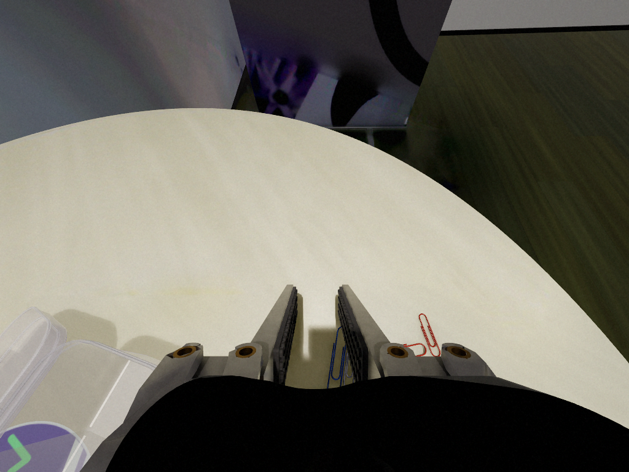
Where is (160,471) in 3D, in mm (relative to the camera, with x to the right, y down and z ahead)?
(-9, 14, 13)

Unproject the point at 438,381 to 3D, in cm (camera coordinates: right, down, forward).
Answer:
(0.8, 1.0, 1.5)

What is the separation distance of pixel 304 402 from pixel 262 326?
0.084 meters

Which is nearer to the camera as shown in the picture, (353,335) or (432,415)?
(432,415)

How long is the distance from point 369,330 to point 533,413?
3.10 inches

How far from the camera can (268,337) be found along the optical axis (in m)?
0.082

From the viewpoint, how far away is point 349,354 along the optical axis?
0.099 metres

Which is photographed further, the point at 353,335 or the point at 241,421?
the point at 353,335

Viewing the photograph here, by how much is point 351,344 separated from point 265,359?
40 mm

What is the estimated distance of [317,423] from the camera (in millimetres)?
14

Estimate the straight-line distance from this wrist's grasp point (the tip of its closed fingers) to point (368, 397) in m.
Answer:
0.137

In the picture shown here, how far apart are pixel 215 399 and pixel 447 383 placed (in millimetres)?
16

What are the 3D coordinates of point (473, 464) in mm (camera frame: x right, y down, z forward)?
(10, 14, 13)

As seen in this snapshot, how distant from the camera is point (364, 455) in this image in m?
0.016

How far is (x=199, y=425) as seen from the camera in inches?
0.55

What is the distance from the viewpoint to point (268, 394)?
15 mm

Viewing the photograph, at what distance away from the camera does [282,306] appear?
0.112 meters

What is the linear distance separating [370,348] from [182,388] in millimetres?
73

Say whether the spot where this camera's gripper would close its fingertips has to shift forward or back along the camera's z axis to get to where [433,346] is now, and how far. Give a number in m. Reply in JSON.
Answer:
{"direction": "forward", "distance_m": 0.021}

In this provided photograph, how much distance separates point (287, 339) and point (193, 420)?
0.087 metres

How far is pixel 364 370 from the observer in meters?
0.077

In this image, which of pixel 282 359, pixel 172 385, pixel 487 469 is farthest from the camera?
pixel 282 359

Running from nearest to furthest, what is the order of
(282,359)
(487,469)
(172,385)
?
1. (487,469)
2. (172,385)
3. (282,359)

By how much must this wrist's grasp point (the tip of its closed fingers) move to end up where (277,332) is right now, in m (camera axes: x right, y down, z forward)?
(-0.017, -0.006, -0.061)

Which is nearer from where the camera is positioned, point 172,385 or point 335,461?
point 335,461

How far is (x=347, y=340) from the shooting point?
0.103m
